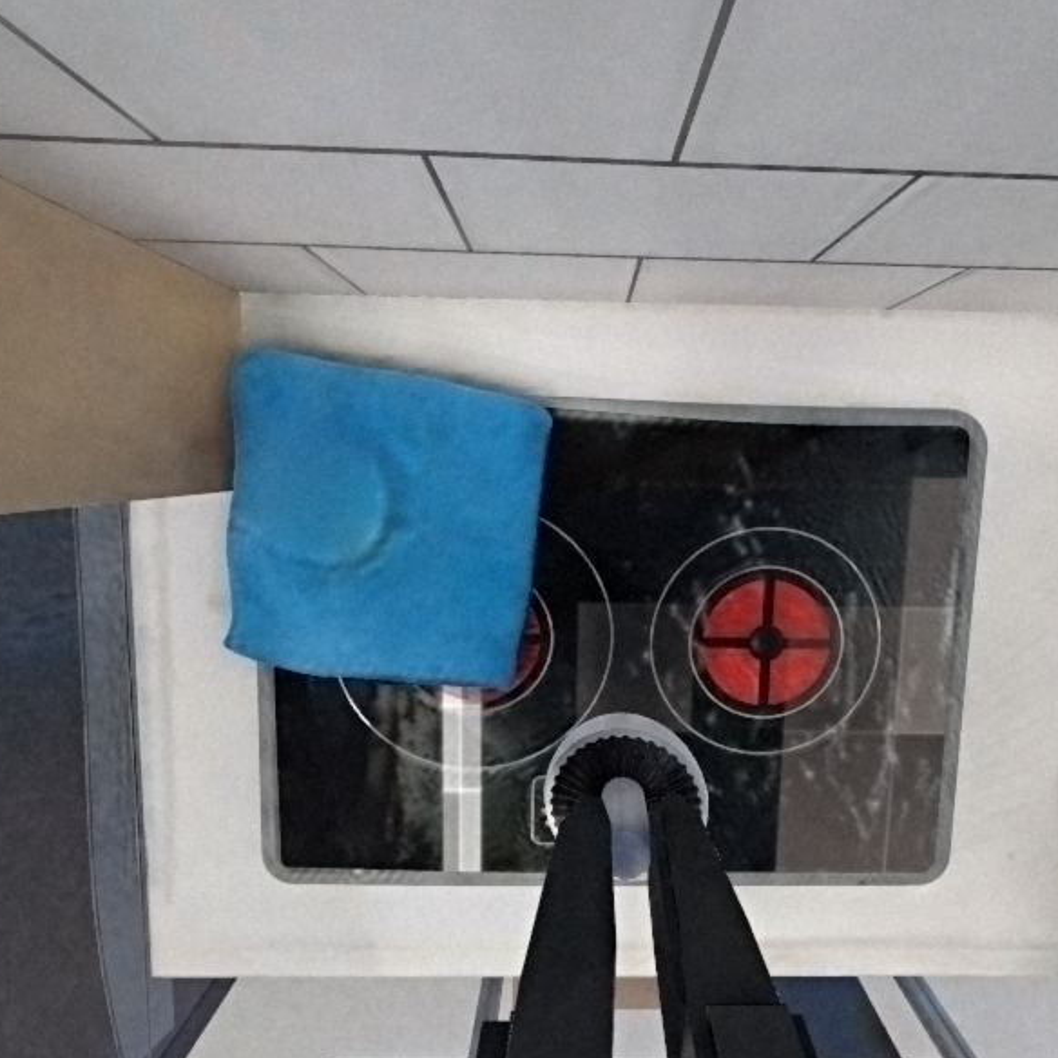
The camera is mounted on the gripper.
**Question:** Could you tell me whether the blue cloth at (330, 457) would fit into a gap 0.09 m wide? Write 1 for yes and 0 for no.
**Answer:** 0

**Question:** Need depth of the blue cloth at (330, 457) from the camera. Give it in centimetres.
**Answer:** ~14.3 cm

